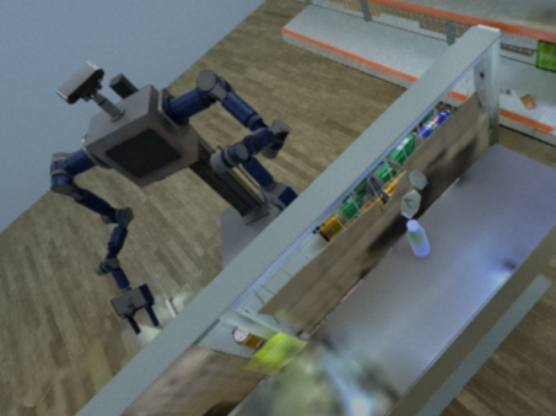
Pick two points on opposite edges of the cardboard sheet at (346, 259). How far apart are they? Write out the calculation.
Actual size ~ 38.8 cm
Opposite edges: (286, 320), (385, 220)
Size in pixels = sqrt((385 - 286)**2 + (320 - 220)**2) = 141 px
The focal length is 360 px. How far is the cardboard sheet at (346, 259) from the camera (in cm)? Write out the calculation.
Depth = focal length * actual size / size in pixels = 360 * 38.8 / 141 = 99.1 cm
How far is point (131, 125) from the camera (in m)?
1.253
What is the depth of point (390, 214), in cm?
102.2
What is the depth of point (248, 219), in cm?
218.3
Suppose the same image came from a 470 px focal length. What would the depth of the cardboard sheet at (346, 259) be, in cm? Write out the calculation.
Depth = focal length * actual size / size in pixels = 470 * 38.8 / 141 = 129.3 cm
